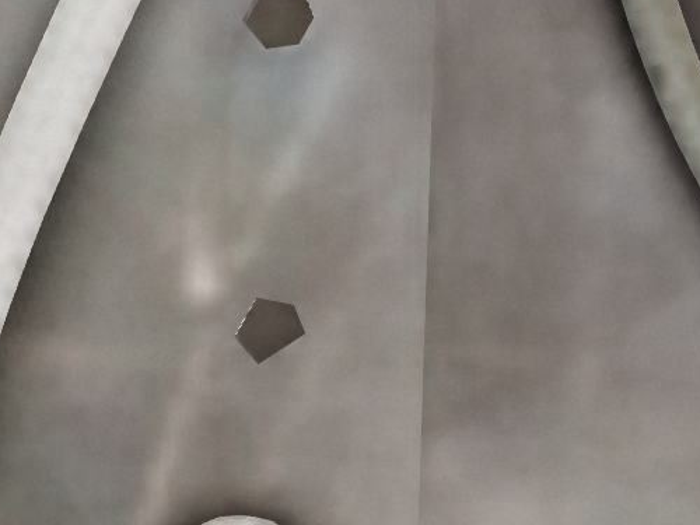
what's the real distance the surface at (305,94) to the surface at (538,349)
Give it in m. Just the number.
0.032
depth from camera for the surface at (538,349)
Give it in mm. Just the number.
115
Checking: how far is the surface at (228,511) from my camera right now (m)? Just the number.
0.103
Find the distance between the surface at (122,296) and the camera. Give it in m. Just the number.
0.103
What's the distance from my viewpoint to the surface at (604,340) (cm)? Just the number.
11.5
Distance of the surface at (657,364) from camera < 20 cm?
Yes
